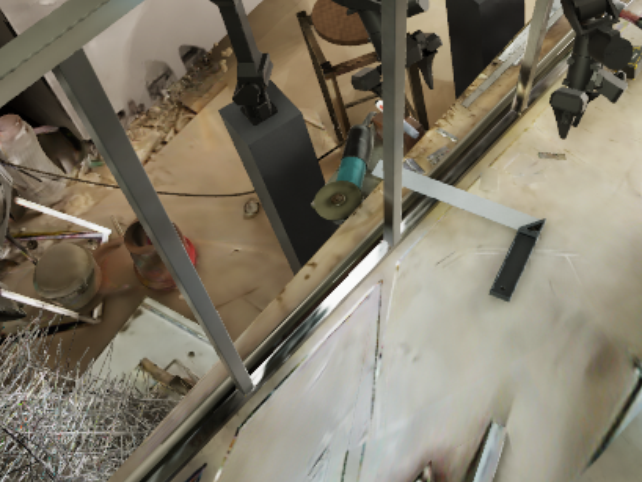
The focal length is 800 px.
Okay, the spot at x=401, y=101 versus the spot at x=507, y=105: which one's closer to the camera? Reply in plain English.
Going with the spot at x=401, y=101.

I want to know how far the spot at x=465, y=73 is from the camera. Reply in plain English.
Approximately 2.12m.

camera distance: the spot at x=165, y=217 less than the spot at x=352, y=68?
yep

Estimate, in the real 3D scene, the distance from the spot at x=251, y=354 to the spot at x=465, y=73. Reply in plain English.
Straight line: 1.08m.

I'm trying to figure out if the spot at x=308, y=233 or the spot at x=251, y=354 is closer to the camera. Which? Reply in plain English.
The nearer one is the spot at x=251, y=354.

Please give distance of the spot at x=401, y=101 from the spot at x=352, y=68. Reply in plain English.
Around 1.07m.

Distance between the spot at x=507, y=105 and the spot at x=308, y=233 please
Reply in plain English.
approx 0.67m

